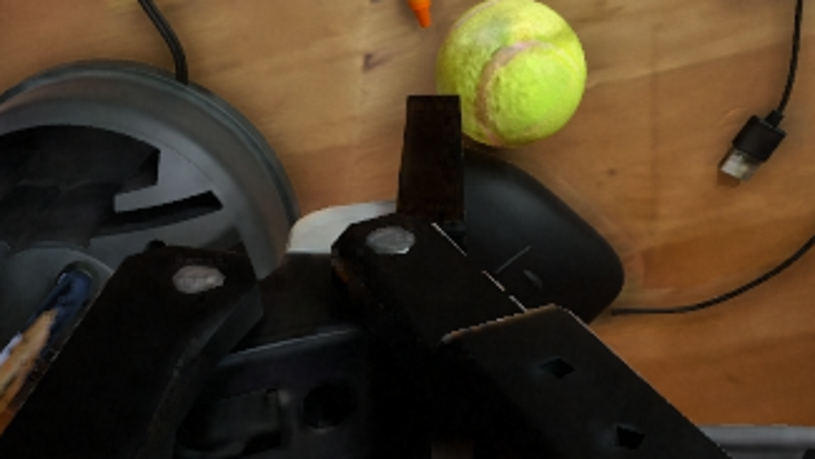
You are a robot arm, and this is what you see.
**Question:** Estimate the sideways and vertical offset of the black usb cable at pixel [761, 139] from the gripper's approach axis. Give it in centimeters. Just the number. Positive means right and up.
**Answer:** [+11.2, -15.4]

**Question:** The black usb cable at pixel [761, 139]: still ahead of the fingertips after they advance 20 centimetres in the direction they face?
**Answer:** Yep.

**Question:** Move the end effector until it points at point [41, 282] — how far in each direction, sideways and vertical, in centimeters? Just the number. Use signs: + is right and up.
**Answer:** [-19.0, -18.9]

